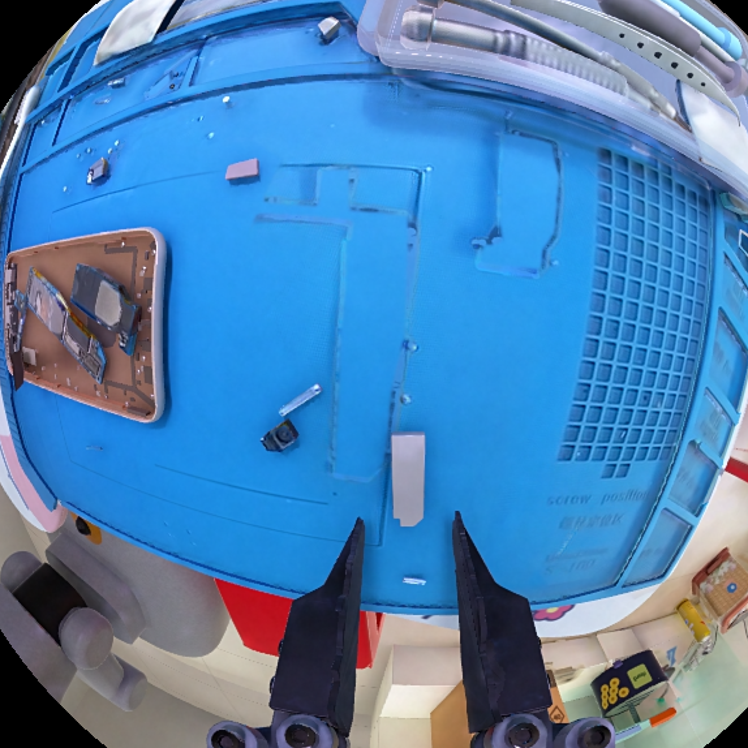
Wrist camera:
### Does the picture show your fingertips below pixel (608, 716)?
Nope.

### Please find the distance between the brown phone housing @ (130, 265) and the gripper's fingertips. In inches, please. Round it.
From the fingertips, the distance to the brown phone housing @ (130, 265) comes to 5 in.

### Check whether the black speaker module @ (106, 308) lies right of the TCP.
nope

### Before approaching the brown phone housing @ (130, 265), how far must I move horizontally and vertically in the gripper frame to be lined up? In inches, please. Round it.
To center the brown phone housing @ (130, 265) on the tool axis, the gripper moves 4 in left and 3 in up.

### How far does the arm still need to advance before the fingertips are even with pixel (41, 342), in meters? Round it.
The approach depth from the fingertips to pixel (41, 342) is about 0.03 m.

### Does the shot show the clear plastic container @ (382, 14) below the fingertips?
Nope.

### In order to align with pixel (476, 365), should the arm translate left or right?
The side of the gripper that pixel (476, 365) is on is the right.

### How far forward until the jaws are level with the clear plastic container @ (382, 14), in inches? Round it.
The clear plastic container @ (382, 14) lies ahead of the gripper tips, along the gripper axis, by 1 in.

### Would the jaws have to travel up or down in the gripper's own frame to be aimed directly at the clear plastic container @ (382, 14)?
In gripper coordinates, pointing straight at the clear plastic container @ (382, 14) requires the gripper to move up.

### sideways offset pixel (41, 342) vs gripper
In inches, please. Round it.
Measured left/right from the fingertips, pixel (41, 342) sits 8 in left.

